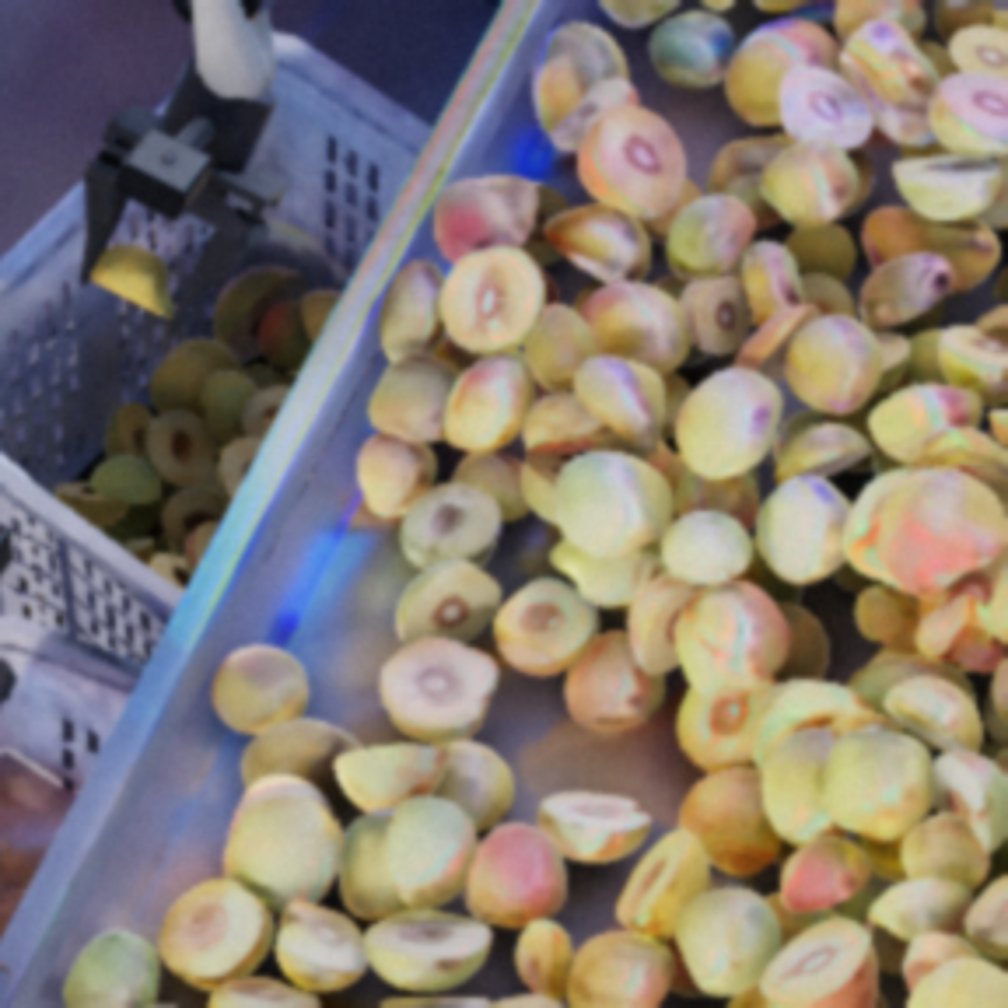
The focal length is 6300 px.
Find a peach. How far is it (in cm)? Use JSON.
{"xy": [425, 880], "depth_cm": 345.2}
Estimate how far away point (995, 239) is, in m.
3.646
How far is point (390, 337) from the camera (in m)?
3.656
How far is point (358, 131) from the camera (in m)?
3.942
